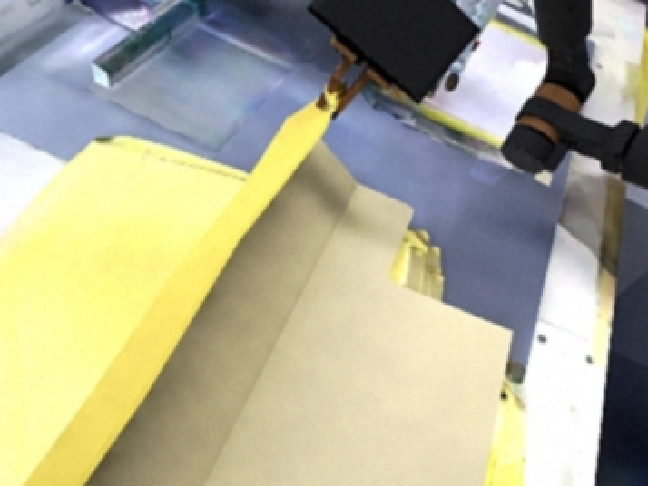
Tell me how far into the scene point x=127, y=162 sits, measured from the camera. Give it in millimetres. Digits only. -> 711
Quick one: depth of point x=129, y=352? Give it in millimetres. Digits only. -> 439
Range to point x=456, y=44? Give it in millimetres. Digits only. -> 513
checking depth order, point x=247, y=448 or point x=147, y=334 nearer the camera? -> point x=147, y=334
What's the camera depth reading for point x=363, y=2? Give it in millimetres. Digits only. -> 502
